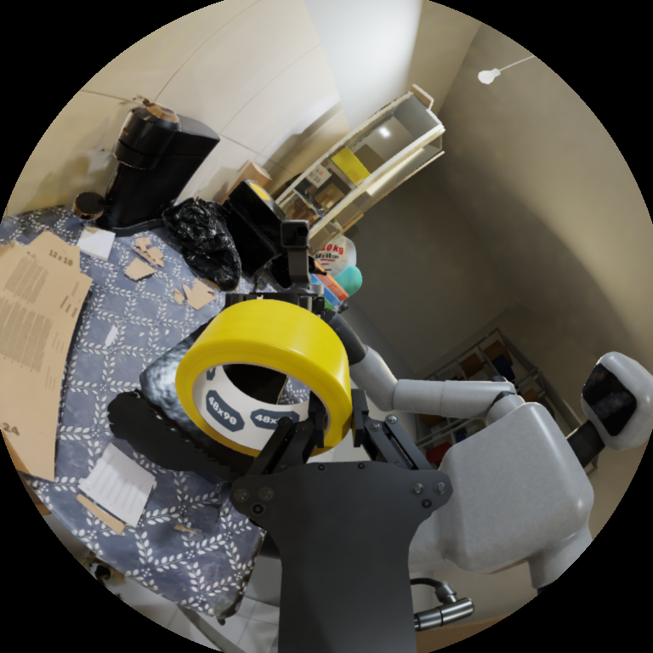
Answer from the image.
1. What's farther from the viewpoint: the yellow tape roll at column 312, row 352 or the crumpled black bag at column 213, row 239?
the crumpled black bag
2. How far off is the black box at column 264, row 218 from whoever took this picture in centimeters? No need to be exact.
67 cm
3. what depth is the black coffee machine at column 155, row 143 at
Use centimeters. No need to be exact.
27 cm
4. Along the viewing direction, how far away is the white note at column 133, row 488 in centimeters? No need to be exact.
19 cm
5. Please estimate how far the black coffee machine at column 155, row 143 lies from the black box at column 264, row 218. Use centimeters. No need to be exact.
43 cm
